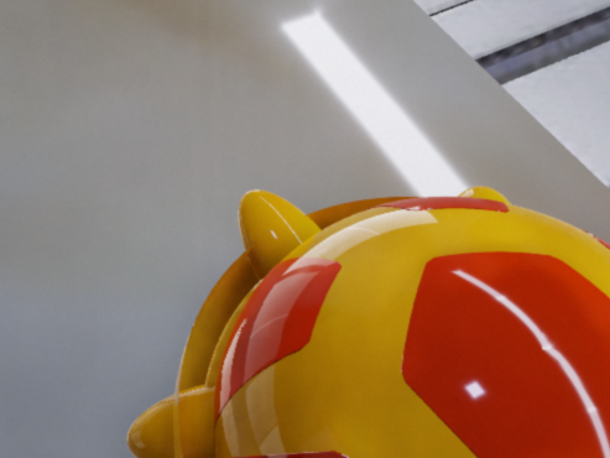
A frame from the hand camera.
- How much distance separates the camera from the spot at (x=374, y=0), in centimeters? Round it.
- 28 centimeters
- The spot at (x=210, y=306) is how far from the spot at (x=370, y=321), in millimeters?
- 34 millimeters
